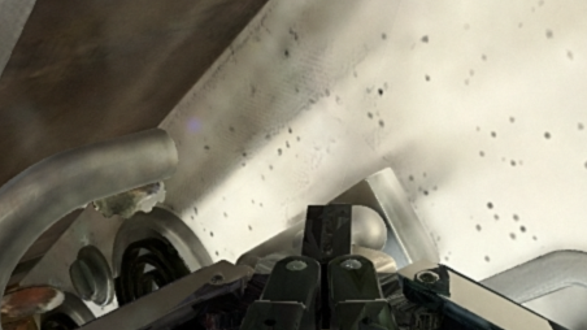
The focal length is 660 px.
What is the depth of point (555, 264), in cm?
27.0
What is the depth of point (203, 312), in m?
0.15
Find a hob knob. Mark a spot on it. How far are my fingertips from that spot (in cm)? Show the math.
Where the fingertips would meet: at (330, 233), depth ≈ 20.9 cm
Hob knob: at (85, 272), depth ≈ 54.8 cm
Ahead = object depth − fingertip depth = 54.8 − 20.9 = 33.9 cm
Right of the fingertips ≈ -21.2 cm
Down from the fingertips ≈ 8.4 cm
Total distance = √(ahead² + right² + down²) = √(33.9² + (-21.2)² + 8.4²) = 40.9 cm
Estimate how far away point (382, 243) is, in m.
0.28
